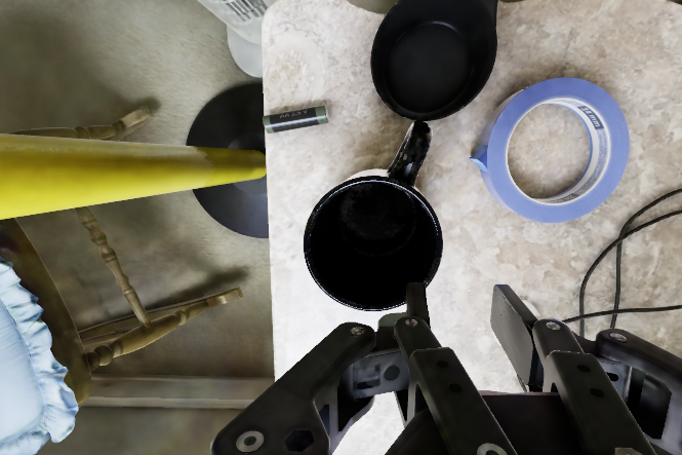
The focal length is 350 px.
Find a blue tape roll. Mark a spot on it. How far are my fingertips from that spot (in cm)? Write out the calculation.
Where the fingertips would meet: at (455, 304), depth ≈ 16.7 cm
Blue tape roll: at (605, 154), depth ≈ 26.9 cm
Ahead = object depth - fingertip depth = 26.9 - 16.7 = 10.2 cm
Right of the fingertips ≈ 13.5 cm
Down from the fingertips ≈ -8.9 cm
Distance = √(ahead² + right² + down²) = √(10.2² + 13.5² + (-8.9)²) = 19.1 cm
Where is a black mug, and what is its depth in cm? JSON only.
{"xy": [345, 256], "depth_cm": 27.8}
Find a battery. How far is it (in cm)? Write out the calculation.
Location: (287, 119)
Opposite edges: (263, 125), (328, 113)
Apparent size = √((328 - 263)² + (125 - 113)²) = 66 px
True size ≈ 5.0 cm
Distance from the camera = focal length × true size / apparent size = 350 × 5.0 / 66 = 26.5 cm
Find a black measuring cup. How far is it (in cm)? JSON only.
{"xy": [418, 75], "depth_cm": 27.6}
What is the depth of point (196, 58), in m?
0.790
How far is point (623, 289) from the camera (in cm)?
31.5
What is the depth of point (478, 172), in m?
0.294
